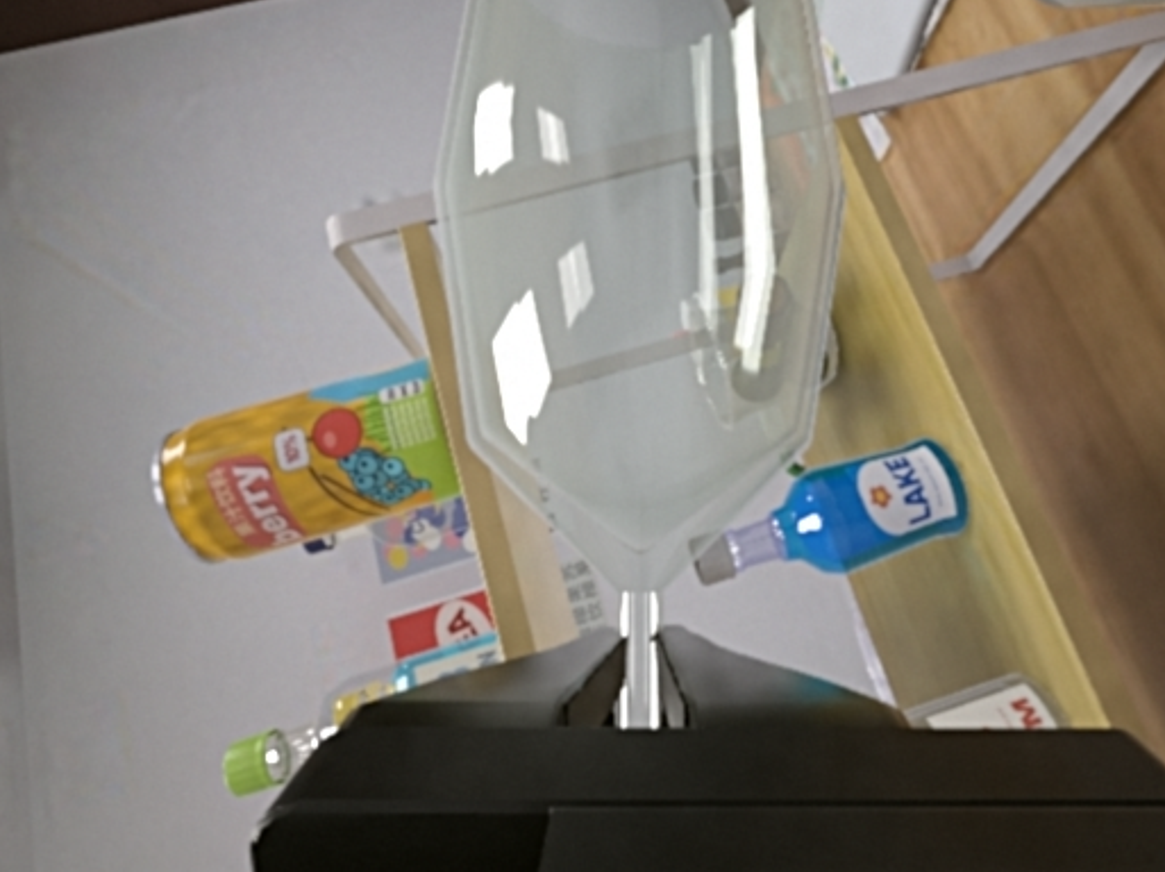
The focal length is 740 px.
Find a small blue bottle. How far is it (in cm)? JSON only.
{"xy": [809, 530], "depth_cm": 26.9}
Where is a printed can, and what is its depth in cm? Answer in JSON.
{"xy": [255, 457], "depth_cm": 26.1}
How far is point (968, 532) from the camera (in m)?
0.282
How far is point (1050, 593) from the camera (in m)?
0.241
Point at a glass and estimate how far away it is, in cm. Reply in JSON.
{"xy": [614, 330], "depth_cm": 10.3}
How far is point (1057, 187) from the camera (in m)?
0.422
